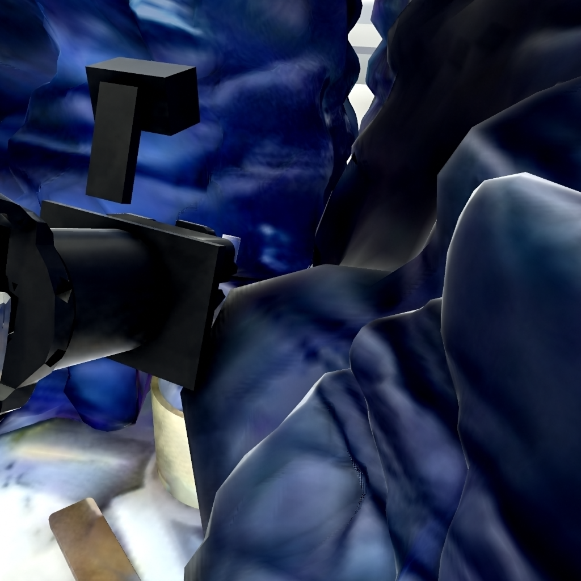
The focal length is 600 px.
Based on this photo, what's the distance between the long brown bar seen at (72, 528) and the spot at pixel (394, 135)?
Answer:
29.3 centimeters
How far away from the viewer does the long brown bar seen at (72, 528) sit?
Answer:
34.2 centimeters
If I drew a straight line from the spot at pixel (257, 88) to the spot at pixel (38, 130), how long would it be?
Answer:
13.6 centimeters
What is the depth value of the spot at pixel (363, 282)?
Answer:
26.8 centimeters
